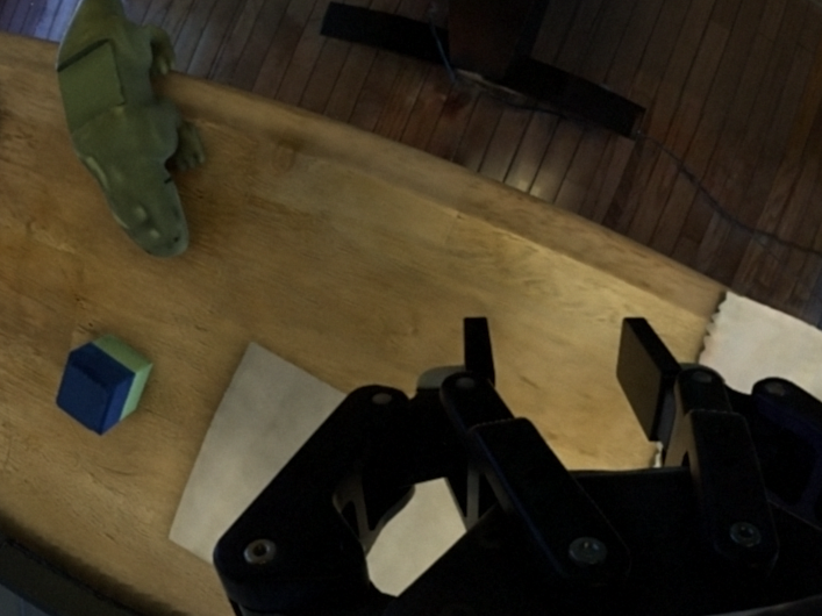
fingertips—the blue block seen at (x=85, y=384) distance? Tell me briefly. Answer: Estimated at 21.5 cm.
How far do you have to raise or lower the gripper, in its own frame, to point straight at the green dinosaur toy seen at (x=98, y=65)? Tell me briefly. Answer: A correction of 10.3 cm up.
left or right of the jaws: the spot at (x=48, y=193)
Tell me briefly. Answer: Left!
